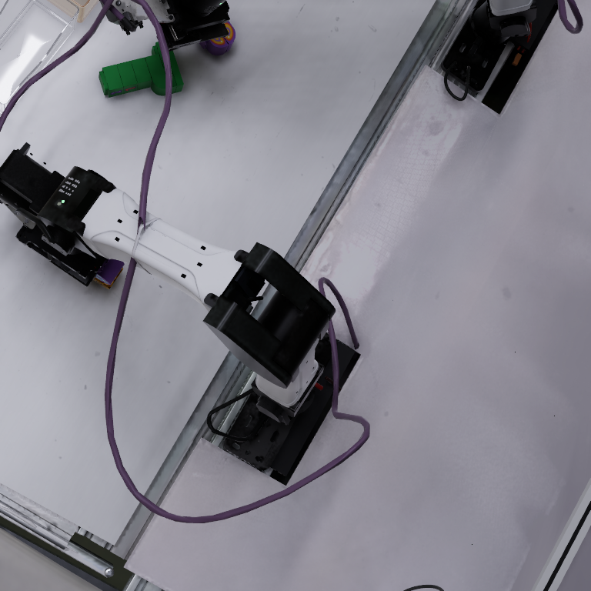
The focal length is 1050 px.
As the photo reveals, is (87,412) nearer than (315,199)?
Yes

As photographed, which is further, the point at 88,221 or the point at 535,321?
the point at 535,321

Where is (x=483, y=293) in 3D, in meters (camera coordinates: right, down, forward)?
(0.263, -0.003, 1.463)

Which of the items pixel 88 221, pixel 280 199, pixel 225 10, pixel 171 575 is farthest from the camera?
pixel 280 199

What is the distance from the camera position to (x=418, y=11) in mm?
1499

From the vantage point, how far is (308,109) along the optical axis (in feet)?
4.746

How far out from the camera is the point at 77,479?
1.325 metres

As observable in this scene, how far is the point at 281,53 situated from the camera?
144.8cm

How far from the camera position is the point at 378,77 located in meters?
1.474

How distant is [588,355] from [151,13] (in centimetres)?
78.9

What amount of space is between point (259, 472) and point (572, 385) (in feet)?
1.516

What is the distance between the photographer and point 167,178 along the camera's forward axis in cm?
139.4

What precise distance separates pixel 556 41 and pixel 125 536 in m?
0.931

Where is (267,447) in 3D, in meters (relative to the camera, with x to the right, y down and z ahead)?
(-0.037, 0.198, 1.360)

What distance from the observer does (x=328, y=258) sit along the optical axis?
1.421 meters

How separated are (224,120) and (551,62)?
49.4 centimetres

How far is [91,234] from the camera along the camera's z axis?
1.019 metres
